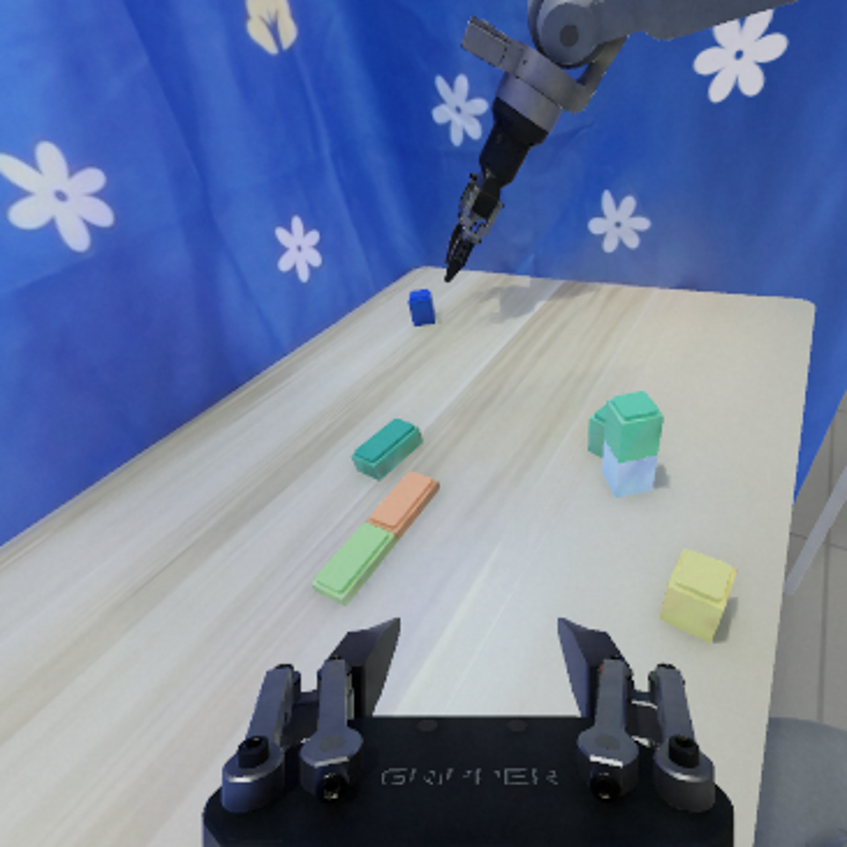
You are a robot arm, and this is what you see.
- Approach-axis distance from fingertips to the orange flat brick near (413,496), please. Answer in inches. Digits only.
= 7.6
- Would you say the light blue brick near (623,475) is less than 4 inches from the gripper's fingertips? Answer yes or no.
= no
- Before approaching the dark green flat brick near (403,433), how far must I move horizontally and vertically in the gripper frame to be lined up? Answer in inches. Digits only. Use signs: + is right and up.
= (-3.0, 3.3)
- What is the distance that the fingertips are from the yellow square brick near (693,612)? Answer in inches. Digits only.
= 5.9
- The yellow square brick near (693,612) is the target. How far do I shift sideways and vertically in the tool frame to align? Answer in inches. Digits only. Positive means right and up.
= (5.0, -1.0)
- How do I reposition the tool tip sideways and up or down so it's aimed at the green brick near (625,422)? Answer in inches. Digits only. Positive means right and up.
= (4.1, 3.6)
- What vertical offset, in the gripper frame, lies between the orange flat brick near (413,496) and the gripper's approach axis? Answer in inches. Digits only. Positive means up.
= 1.2
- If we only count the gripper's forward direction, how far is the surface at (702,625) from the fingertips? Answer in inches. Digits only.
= 3.1
